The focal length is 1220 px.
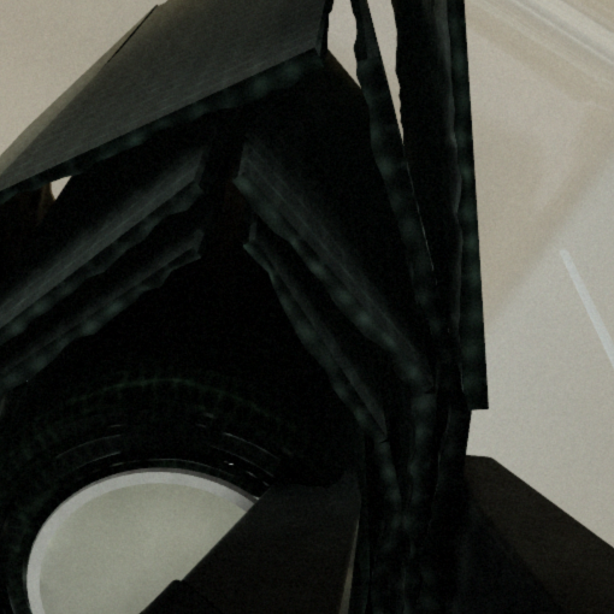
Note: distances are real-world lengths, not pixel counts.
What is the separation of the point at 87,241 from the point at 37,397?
1.4 centimetres

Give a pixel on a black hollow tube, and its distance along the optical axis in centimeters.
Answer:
[282, 334], 11.0 centimeters

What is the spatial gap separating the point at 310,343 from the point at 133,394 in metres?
0.014

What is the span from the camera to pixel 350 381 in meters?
0.097

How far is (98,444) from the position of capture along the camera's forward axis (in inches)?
3.78

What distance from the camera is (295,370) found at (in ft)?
0.348

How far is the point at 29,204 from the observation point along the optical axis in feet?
0.613

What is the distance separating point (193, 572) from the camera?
0.259 feet

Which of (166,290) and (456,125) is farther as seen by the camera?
(166,290)

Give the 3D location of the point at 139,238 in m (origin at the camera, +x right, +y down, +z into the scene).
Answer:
(-0.013, -0.005, 0.093)

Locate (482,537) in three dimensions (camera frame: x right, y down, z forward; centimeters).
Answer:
(1.3, 1.7, 9.4)

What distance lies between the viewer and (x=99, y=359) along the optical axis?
103mm

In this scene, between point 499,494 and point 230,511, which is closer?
point 499,494

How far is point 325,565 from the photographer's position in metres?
0.082

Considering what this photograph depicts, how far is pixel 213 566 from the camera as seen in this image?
0.080m

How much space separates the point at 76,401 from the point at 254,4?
54 mm

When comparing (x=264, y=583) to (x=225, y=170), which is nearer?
(x=264, y=583)
